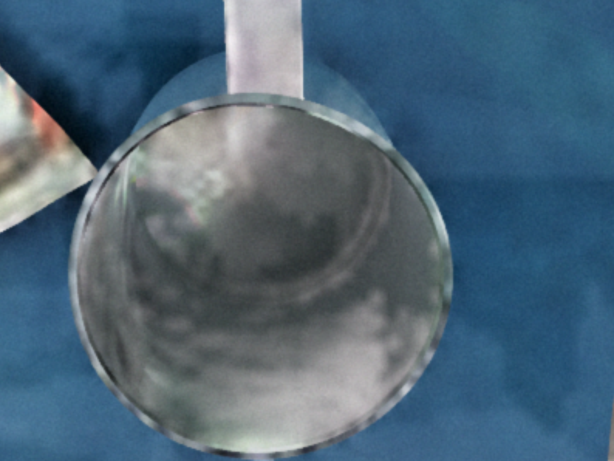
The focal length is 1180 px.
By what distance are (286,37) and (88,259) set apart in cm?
5.4

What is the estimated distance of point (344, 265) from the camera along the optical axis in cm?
28.7

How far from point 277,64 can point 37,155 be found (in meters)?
0.088

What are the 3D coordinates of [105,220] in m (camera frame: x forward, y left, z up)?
(0.232, 0.040, 0.002)

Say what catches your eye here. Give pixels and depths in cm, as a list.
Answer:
- silver metal cup [218,308]: 27.8 cm

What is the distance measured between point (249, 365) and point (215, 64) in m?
0.064

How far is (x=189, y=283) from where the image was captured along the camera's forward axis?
0.285 metres

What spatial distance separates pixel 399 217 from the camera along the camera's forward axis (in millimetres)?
255

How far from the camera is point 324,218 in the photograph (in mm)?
285

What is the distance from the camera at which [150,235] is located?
0.284 metres

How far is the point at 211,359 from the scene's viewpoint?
24.5 cm

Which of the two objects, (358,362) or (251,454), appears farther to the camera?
(358,362)

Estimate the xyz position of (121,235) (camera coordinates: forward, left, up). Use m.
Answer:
(0.254, 0.040, -0.001)

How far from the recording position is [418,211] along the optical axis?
0.723ft

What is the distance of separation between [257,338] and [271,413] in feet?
0.139

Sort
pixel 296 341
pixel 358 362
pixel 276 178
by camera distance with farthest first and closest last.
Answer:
1. pixel 276 178
2. pixel 296 341
3. pixel 358 362

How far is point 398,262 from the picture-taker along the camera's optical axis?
0.247m

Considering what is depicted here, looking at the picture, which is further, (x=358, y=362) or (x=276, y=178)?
(x=276, y=178)
